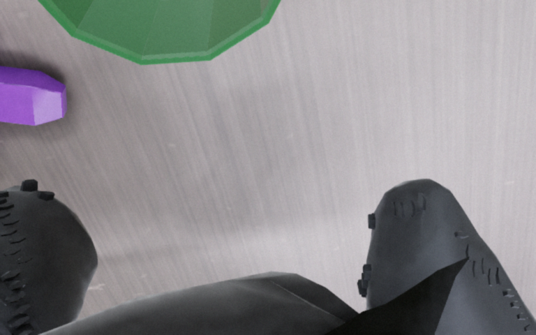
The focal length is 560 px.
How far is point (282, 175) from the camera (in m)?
0.202
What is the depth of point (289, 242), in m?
0.223
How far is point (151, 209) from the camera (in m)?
0.210
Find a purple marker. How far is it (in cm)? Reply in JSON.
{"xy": [40, 99], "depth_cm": 16.9}
